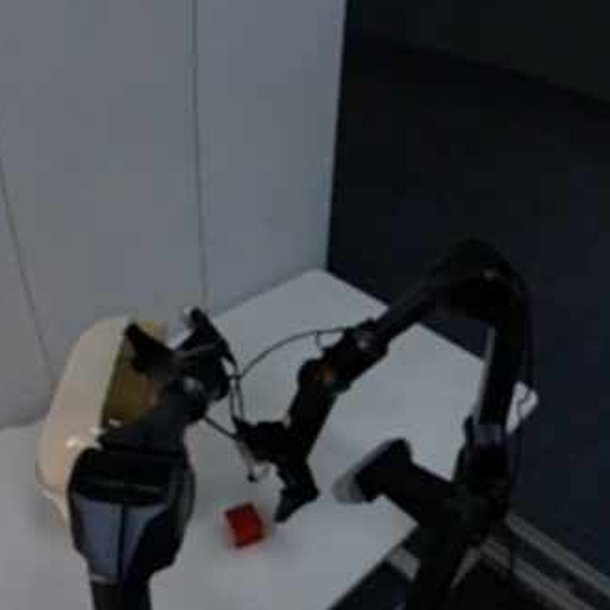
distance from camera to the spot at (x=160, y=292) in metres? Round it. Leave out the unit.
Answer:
1.3
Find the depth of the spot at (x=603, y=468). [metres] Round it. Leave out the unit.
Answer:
2.0
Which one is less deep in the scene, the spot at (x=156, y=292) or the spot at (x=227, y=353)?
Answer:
spot at (x=227, y=353)
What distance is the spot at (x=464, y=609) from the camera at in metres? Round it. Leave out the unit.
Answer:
0.8
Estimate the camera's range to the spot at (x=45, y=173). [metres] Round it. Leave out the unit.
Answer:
1.0
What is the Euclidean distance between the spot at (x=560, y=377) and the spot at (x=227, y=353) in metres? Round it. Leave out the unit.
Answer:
2.0
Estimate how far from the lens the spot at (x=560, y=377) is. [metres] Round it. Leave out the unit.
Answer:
2.4
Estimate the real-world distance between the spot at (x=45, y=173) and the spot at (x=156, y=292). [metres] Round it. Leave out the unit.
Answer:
0.4
